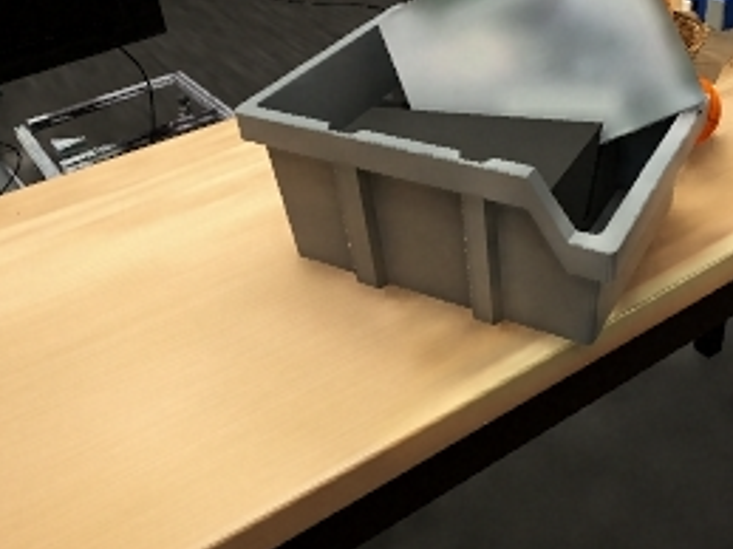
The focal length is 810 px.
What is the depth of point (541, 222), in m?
0.600
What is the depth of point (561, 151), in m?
0.722
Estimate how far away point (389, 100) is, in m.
0.834
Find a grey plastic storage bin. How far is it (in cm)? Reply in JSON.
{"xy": [479, 236], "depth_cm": 64.6}
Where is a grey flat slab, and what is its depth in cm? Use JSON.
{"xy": [621, 52], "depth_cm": 75.7}
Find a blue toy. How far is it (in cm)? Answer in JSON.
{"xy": [725, 1], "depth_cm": 116.1}
